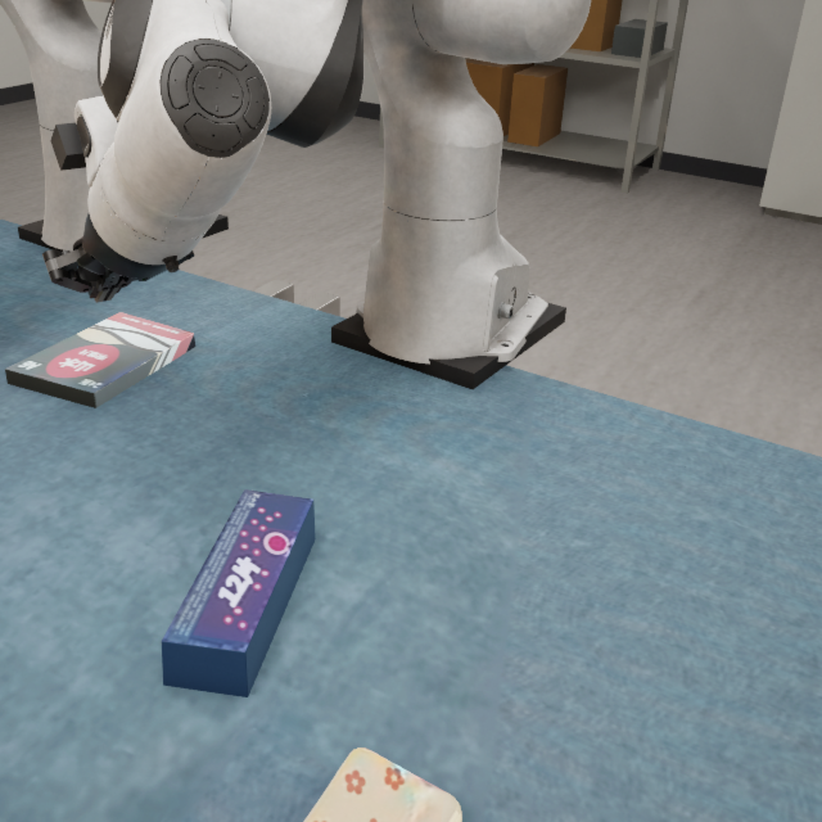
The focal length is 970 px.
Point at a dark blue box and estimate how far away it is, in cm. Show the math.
Pixel: (265, 563)
Endpoints: (197, 575), (284, 612)
Span in the image = √((284 − 197)² + (612 − 575)²) = 95 px
Physical span ≈ 6.3 cm
Depth = focal length × physical span / span in the image = 970 × 6.3 / 95 = 64.3 cm
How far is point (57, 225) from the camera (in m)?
1.18
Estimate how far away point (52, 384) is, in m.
0.88
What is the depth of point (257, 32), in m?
0.66
